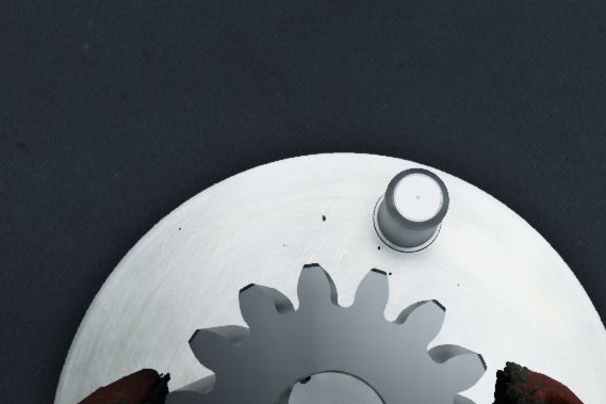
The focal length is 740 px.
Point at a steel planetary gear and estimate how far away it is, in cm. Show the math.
Position in the image: (381, 355)
Opposite edges: (210, 369), (486, 369)
Span in pixels = 486 - 210 = 276 px
Real span: about 3.4 cm
Depth = focal length * real span / span in pixels = 740 * 3.4 / 276 = 9.1 cm
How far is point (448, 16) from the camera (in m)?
0.210
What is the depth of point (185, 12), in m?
0.207
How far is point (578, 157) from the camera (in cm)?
20.1
